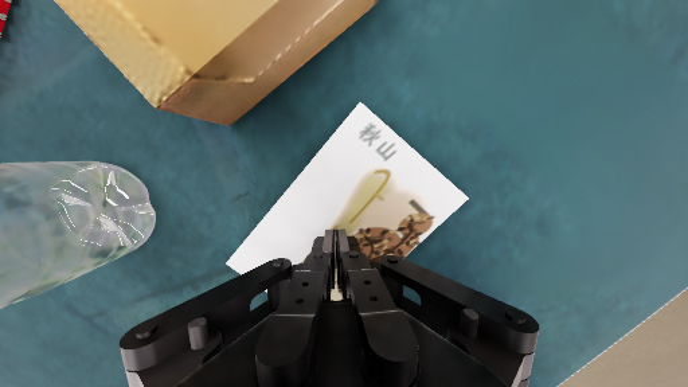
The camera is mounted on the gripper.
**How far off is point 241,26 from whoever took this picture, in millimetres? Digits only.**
81

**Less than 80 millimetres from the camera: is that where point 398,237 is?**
no

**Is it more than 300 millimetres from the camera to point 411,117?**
no

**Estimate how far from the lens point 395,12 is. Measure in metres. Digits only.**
0.135

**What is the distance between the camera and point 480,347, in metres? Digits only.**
0.069

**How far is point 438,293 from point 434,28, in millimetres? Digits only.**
149

